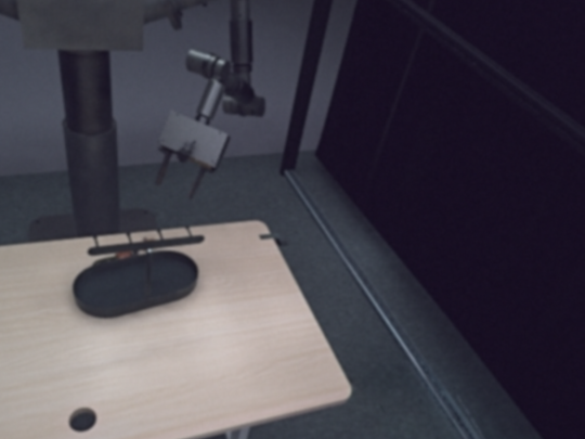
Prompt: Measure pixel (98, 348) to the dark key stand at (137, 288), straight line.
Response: About 0.19m apart.

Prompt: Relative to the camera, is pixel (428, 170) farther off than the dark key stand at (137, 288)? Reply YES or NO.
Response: YES

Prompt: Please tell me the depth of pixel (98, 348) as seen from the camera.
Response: Pixel (98, 348) sits about 1.04m away.

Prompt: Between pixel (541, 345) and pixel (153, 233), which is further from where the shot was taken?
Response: The farther one is pixel (541, 345).

